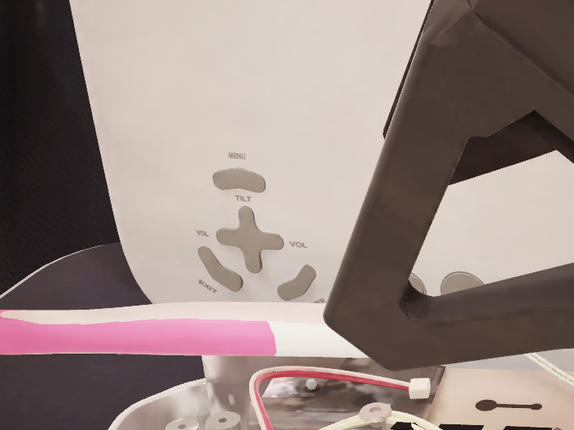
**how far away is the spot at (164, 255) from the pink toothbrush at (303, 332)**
13.2 inches

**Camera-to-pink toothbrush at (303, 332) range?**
12.5 inches

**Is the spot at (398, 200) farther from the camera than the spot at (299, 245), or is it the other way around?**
the spot at (299, 245)

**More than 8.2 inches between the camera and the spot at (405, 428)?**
yes

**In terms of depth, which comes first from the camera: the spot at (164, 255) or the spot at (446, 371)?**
the spot at (446, 371)

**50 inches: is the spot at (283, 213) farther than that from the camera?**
no

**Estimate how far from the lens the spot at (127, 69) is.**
24.5 inches

